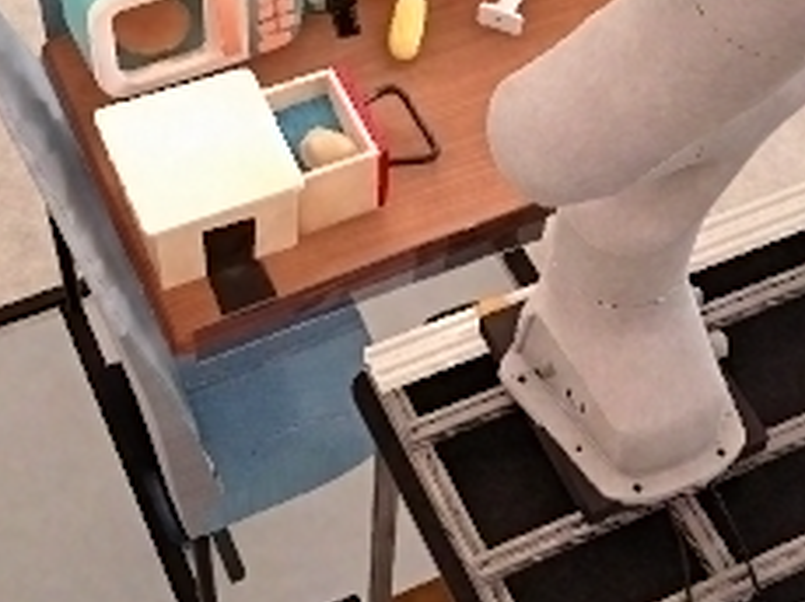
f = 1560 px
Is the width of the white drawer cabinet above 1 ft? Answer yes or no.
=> no
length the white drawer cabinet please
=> 0.7 ft
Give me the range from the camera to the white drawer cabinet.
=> 4.5 ft
